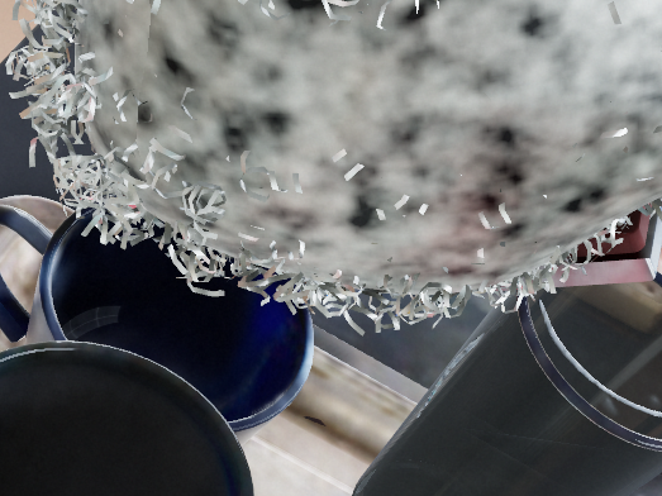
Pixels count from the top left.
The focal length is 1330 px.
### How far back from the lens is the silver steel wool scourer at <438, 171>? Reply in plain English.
The depth is 11.5 cm.

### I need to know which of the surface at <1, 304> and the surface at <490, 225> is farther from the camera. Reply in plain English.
I'd go with the surface at <1, 304>.

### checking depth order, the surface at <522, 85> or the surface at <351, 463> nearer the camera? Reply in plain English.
The surface at <522, 85> sits closer.

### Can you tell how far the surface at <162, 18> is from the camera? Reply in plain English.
Roughly 11.1 cm.

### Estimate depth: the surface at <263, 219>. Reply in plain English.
12.1 cm from the camera.

